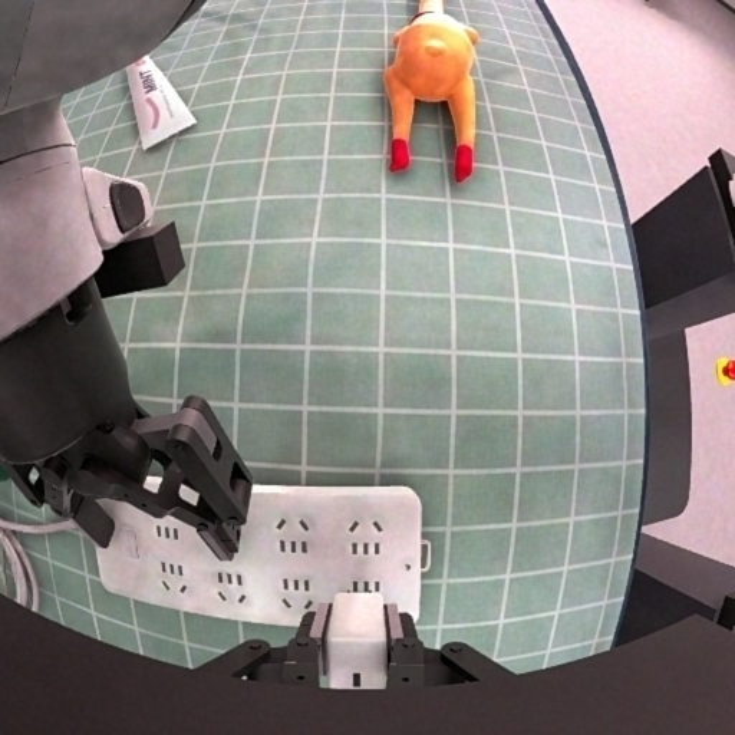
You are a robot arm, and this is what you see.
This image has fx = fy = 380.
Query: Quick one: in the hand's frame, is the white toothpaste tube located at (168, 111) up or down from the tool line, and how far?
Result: 378 millimetres up
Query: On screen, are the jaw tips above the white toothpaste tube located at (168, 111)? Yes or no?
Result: no
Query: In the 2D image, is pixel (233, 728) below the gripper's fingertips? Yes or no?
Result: yes
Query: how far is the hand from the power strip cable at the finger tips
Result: around 277 millimetres
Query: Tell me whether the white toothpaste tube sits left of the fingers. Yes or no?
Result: yes
